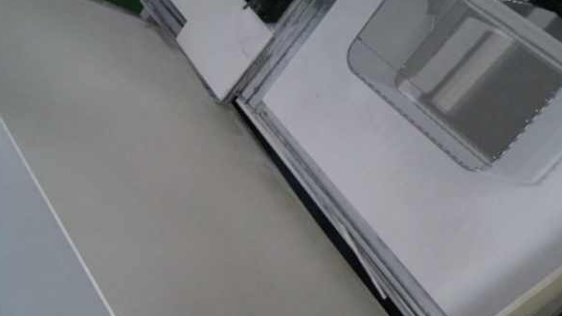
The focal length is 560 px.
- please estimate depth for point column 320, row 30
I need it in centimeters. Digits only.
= 116.1
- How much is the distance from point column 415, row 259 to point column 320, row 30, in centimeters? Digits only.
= 50.6
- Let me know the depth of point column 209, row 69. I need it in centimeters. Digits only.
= 132.3
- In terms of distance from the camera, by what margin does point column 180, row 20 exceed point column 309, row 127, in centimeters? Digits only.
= 24.2
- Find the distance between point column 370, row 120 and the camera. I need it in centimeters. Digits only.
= 107.5
